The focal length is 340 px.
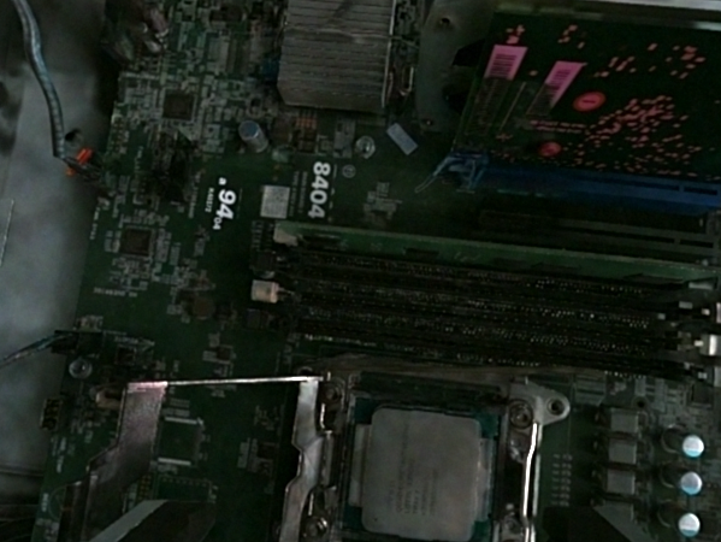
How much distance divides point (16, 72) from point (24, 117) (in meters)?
0.021

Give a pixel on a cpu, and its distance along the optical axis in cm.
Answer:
(385,490), 11.5 cm

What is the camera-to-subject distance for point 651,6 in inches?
2.67

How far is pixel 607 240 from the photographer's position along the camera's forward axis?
0.388 feet

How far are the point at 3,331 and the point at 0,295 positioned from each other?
1.6 centimetres

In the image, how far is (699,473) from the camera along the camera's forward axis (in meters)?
0.112

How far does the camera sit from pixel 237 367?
5.29 inches

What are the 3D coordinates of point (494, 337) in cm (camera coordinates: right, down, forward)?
(5.2, 2.6, 12.7)

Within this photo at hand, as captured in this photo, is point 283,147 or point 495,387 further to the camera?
point 283,147

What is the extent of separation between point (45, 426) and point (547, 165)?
0.209m

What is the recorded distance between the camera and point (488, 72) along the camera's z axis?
0.288 feet

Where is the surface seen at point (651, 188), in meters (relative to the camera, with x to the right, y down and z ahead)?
(0.106, -0.030, 0.119)

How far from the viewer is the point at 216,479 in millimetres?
129

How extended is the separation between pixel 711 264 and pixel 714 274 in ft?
0.142

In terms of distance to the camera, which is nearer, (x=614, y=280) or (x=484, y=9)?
(x=484, y=9)

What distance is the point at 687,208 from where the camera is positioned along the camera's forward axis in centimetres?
12.1

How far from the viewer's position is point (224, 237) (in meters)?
0.143

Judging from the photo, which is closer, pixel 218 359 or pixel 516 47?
pixel 516 47
